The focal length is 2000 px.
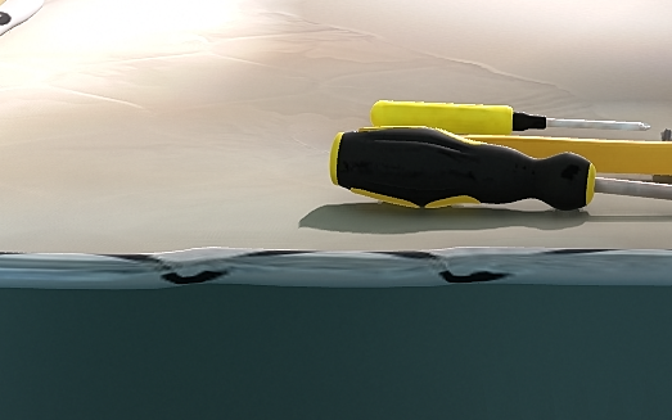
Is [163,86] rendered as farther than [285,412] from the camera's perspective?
Yes

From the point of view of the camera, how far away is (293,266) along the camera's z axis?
0.756 metres

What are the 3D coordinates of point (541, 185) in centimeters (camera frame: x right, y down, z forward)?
(8.5, -1.0, 82.2)

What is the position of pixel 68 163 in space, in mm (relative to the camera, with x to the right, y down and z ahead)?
(-122, -21, 916)

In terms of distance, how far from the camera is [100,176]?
896 mm

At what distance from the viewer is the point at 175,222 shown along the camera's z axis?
2.712 feet

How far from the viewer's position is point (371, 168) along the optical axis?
83.0 centimetres

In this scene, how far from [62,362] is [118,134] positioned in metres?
0.197

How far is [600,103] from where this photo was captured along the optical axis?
3.397ft

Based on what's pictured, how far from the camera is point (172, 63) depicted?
1.095 meters

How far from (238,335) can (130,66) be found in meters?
0.342

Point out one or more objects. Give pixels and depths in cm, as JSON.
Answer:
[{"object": "small yellow screwdriver", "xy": [451, 113], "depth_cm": 96.3}]

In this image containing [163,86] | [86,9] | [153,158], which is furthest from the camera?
[86,9]

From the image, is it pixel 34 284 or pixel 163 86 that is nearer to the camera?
pixel 34 284

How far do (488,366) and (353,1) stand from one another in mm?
514

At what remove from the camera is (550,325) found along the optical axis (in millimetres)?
767

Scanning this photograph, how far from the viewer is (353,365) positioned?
0.779 m

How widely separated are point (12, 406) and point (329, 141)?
9.02 inches
